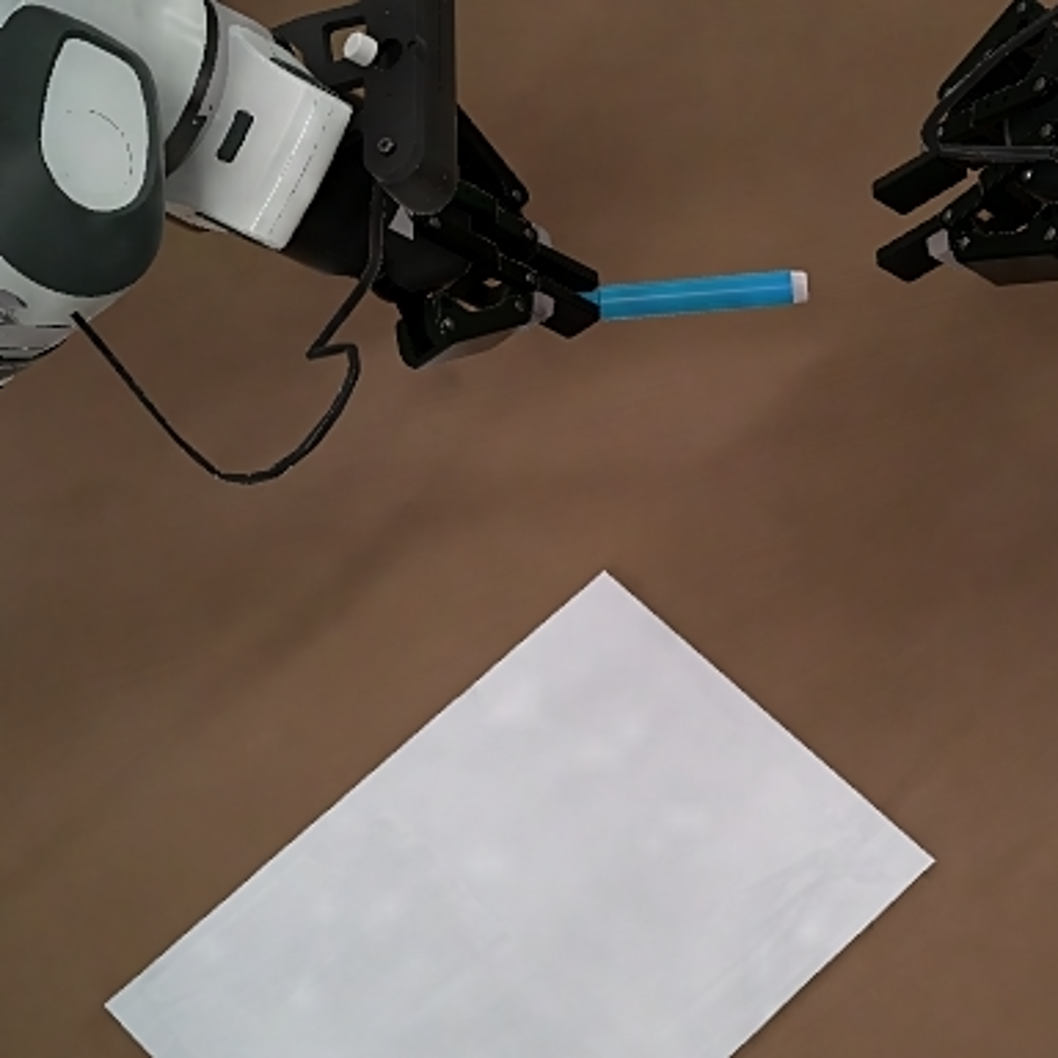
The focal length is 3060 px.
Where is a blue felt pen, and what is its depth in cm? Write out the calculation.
Pixel: (613, 301)
Edge pixels: (598, 303), (806, 286)
Size in pixels = √((806 - 598)² + (303 - 286)²) = 209 px
Physical size ≈ 9.3 cm
Distance = focal length × physical size / size in pixels = 3060 × 9.3 / 209 = 136.2 cm
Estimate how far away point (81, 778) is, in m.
1.377
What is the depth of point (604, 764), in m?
1.358
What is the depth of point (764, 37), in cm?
156.7
